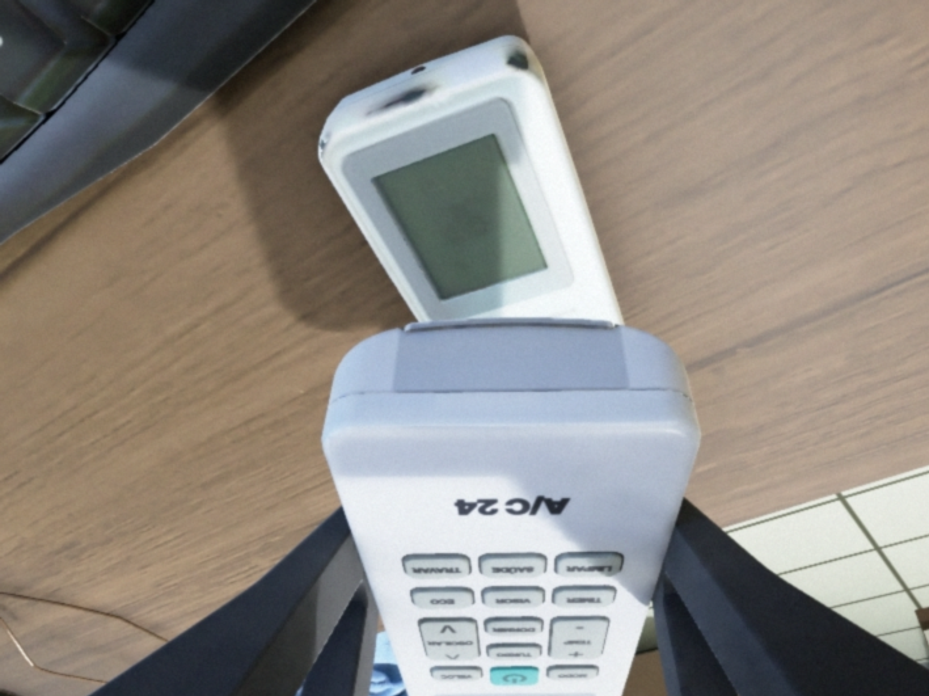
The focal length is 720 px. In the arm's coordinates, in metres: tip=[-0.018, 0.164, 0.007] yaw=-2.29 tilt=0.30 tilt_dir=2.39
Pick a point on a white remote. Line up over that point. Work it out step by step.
White remote: pixel (452, 130)
Where the gripper would land: (512, 494)
Error right in the picture ≈ -0.010 m
Error up in the picture ≈ 0.038 m
Picture right, in the arm's axes = (cos(yaw), sin(yaw)) = (cos(-2.29), sin(-2.29)) = (-0.659, -0.752)
Picture up, in the arm's axes = (-sin(yaw), cos(yaw)) = (0.752, -0.659)
Move = error right × picture right + error up × picture up = -0.010 × (-0.659, -0.752) + 0.038 × (0.752, -0.659) = (0.035, -0.018) m
New position = tip + move = (-0.018, 0.164) + (0.035, -0.018) = (0.017, 0.146) m
Distance to move = √(0.035² + (-0.018)²) = 0.039 m
Lined up before the move (within 0.02 m)? 0.039 ≥ 0.02, so no
